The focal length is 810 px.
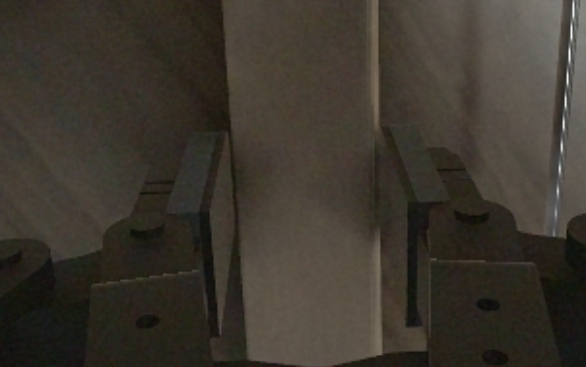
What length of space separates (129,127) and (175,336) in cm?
9.5

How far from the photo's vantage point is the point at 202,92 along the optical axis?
0.168 metres

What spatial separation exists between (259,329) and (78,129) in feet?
0.183

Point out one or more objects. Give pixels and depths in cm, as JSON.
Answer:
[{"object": "wooden bar", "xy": [317, 232], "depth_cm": 15.3}]

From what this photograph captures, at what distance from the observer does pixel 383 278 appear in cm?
18.6

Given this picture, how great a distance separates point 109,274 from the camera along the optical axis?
4.11 inches

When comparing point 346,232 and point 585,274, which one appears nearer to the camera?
point 585,274

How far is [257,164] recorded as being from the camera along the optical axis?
5.88 inches

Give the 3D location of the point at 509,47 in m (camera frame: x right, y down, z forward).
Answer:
(0.045, -0.028, 0.164)

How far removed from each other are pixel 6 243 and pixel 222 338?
0.291ft

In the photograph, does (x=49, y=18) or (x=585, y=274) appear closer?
(x=585, y=274)

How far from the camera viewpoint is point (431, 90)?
0.168m

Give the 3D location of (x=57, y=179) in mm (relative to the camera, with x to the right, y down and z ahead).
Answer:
(-50, -1, 176)

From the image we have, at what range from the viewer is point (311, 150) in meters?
0.146

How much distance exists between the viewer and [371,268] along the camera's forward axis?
154 mm

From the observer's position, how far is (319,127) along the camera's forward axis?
14.4cm

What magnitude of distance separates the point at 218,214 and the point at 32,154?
0.195 ft
